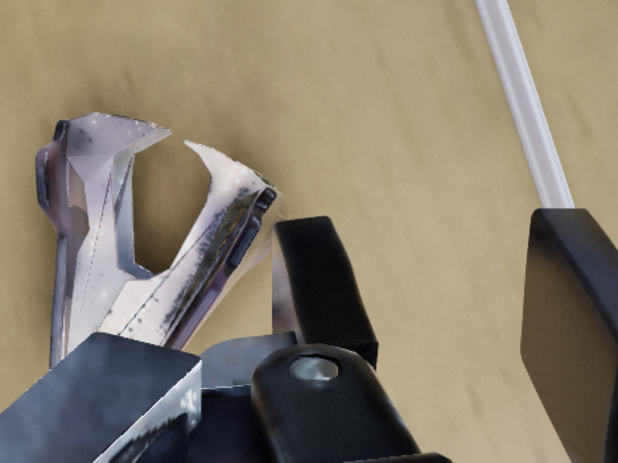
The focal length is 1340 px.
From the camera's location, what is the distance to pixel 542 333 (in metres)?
0.167

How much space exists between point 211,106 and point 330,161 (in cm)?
2.7

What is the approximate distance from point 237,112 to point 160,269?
35mm

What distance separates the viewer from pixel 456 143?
27.0 centimetres

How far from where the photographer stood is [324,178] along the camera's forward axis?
0.888 ft

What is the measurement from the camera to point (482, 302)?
0.871 feet

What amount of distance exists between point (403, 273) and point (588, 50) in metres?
0.057

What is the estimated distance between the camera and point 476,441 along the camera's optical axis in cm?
26.2

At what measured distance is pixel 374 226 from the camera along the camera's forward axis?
0.882 feet

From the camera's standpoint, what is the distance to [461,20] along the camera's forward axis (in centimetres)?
27.3

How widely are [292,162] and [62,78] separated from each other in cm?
5.1

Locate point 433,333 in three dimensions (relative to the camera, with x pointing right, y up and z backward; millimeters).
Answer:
(24, -20, -265)

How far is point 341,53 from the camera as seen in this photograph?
10.76 inches

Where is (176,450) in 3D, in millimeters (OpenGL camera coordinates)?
(-12, -19, -117)
